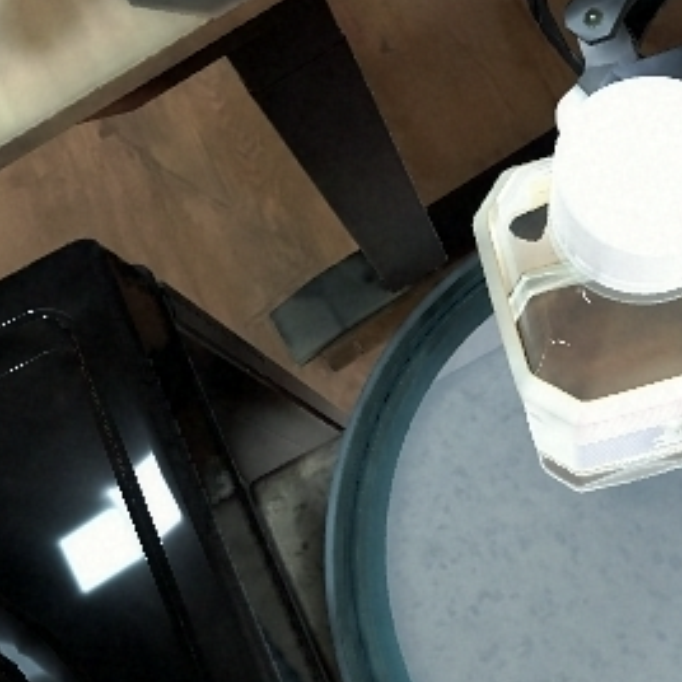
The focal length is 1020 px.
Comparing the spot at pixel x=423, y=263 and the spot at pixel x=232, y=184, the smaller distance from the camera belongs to the spot at pixel x=423, y=263.
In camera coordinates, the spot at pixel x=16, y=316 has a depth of 373 mm.
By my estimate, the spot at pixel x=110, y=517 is 362 mm from the camera.
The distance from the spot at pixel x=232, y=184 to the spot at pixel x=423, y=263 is 351 mm.
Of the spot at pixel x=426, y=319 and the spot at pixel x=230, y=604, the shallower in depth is the spot at pixel x=230, y=604.
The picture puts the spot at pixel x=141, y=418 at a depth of 353 mm.
